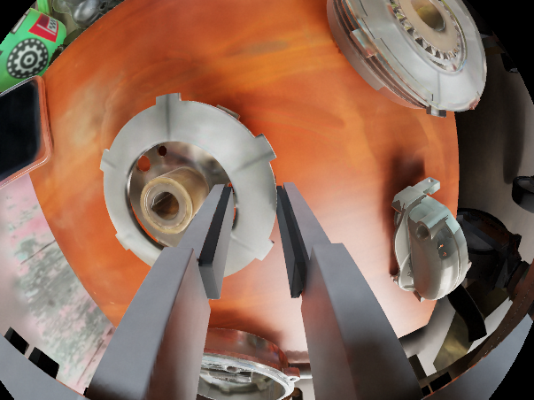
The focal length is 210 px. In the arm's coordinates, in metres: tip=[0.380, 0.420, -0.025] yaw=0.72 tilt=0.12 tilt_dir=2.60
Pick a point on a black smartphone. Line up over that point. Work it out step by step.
Black smartphone: at (31, 149)
Where the gripper would land: (256, 184)
Gap right in the image ≈ -0.168 m
Gap up in the image ≈ 0.045 m
Image right, in the arm's axes = (cos(yaw), sin(yaw)) = (cos(0.72), sin(0.72)) = (0.752, 0.659)
Image up, in the arm's axes = (-sin(yaw), cos(yaw)) = (-0.659, 0.752)
Move = gap right × image right + gap up × image up = -0.168 × (0.752, 0.659) + 0.045 × (-0.659, 0.752) = (-0.156, -0.077) m
New position = tip + move = (0.380, 0.420) + (-0.156, -0.077) = (0.224, 0.343) m
Length of the move = √((-0.156)² + (-0.077)²) = 0.174 m
Lined up already (within 0.02 m)? 0.174 ≥ 0.02, so no
